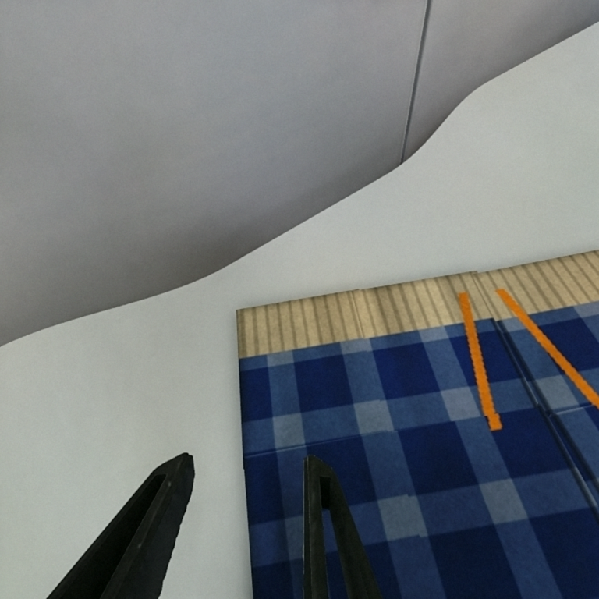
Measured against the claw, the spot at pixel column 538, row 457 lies right.
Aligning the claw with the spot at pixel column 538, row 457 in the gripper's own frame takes 118 mm right and 27 mm down.
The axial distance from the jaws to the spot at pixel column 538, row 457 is 35 mm.
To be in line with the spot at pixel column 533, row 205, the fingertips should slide 171 mm right.
